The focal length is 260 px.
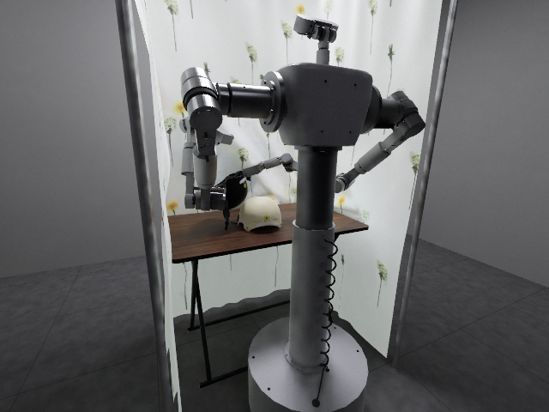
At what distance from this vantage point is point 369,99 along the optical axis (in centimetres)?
85.3

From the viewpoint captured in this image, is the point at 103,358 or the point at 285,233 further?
the point at 103,358

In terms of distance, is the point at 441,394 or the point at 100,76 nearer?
the point at 441,394

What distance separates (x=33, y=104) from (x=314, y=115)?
2433 mm

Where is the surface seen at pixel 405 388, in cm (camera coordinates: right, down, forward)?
(64.8, 90.3, 129.3)

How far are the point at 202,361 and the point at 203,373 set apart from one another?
8.0 centimetres

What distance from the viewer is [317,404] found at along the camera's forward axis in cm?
92.3

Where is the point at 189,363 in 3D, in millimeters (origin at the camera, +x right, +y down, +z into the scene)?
(-462, 853, 1415)

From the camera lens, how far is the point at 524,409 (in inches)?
47.21

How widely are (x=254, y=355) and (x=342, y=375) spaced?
14.60 inches

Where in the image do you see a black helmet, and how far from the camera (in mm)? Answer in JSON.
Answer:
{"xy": [234, 195], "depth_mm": 1256}

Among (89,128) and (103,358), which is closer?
(103,358)

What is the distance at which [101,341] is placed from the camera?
61.32 inches

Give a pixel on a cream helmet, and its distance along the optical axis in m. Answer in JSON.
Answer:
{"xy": [255, 216], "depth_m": 1.259}

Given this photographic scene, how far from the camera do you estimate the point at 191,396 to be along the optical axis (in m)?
1.23

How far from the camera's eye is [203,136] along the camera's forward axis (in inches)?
28.33

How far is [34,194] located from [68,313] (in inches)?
43.07

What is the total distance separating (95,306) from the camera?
1866mm

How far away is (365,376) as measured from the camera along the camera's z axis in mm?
1039
